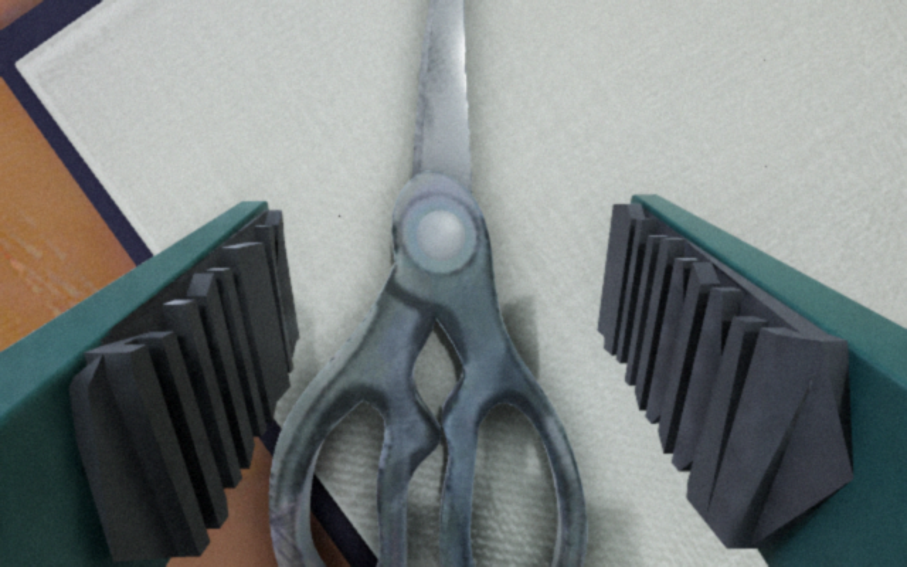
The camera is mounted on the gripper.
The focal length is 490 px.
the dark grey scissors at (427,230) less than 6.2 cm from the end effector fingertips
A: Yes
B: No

A: Yes

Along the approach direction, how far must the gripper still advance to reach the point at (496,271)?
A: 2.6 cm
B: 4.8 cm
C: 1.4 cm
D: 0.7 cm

B: 4.8 cm

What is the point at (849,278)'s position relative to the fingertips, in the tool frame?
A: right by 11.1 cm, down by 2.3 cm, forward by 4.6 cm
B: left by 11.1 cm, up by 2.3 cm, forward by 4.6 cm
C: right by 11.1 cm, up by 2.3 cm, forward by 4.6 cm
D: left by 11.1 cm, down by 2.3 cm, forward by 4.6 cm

A: right by 11.1 cm, down by 2.3 cm, forward by 4.6 cm

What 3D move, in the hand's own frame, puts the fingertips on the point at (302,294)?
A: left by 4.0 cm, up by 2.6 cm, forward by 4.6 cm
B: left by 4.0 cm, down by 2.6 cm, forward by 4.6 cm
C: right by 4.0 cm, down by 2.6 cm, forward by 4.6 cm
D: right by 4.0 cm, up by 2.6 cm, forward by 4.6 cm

B: left by 4.0 cm, down by 2.6 cm, forward by 4.6 cm

